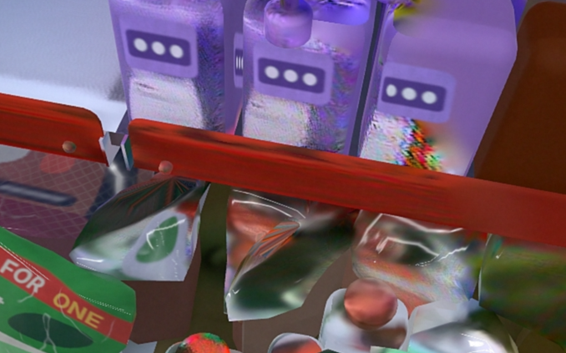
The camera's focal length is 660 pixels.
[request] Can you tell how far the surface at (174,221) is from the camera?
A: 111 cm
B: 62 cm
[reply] B
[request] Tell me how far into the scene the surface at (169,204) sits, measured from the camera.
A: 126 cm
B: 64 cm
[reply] B
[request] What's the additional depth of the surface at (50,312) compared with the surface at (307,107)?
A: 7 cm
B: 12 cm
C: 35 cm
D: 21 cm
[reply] B
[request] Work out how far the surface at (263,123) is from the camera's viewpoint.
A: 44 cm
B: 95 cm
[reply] A
